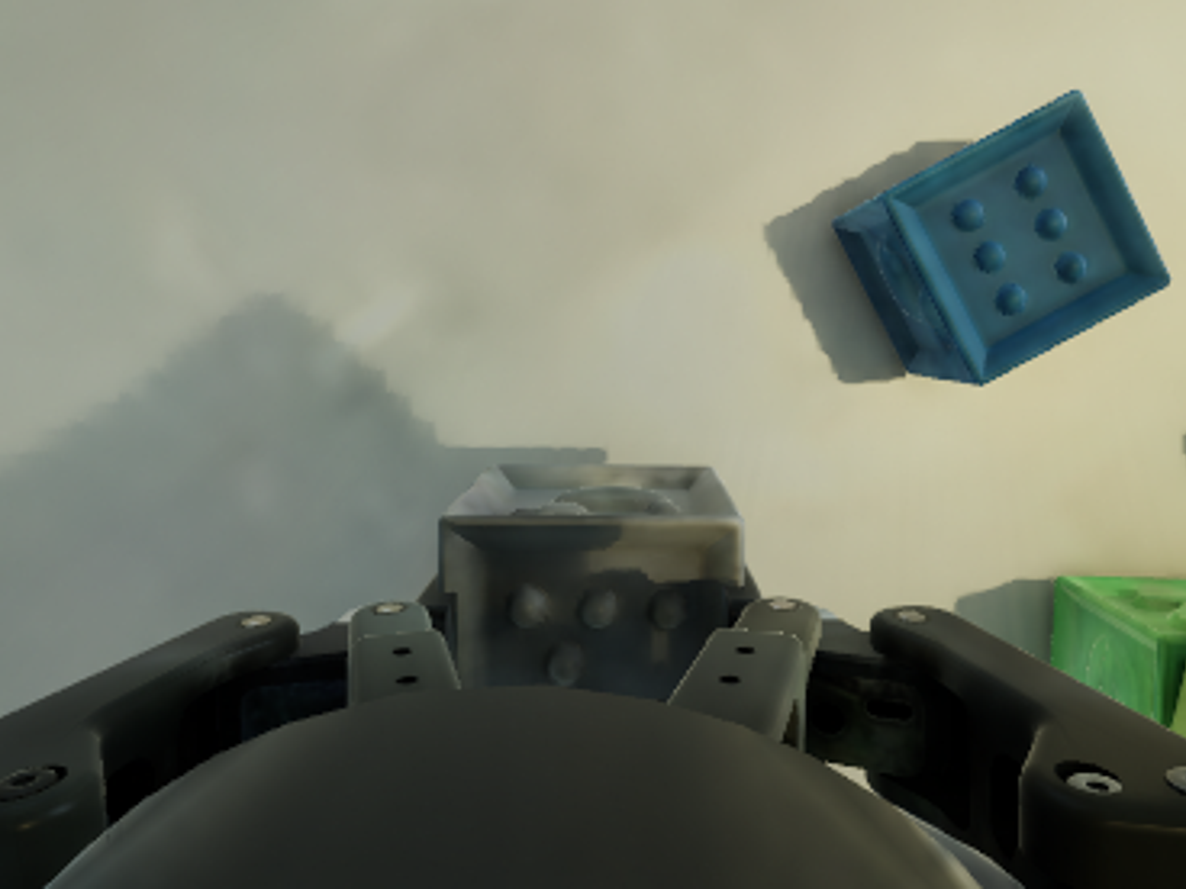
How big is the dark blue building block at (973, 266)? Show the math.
Actual size ≈ 7.4 cm
Opposite edges: (880, 317), (1127, 184)
Apparent size = √((1127 - 880)² + (317 - 184)²) = 281 px
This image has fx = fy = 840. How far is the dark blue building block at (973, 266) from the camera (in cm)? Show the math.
Depth = focal length × actual size / apparent size = 840 × 7.4 / 281 = 22.1 cm
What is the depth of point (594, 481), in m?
0.197
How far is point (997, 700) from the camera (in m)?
0.103
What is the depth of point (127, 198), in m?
0.261
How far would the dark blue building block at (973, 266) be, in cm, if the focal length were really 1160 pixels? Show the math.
Depth = focal length × actual size / apparent size = 1160 × 7.4 / 281 = 30.5 cm
